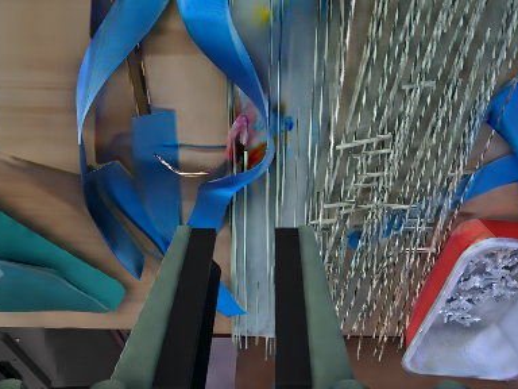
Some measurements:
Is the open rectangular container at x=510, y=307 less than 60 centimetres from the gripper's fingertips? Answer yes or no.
yes

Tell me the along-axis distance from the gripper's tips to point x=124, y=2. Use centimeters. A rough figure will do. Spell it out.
thirteen centimetres

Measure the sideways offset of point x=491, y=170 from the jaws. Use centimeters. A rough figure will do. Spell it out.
right by seventeen centimetres

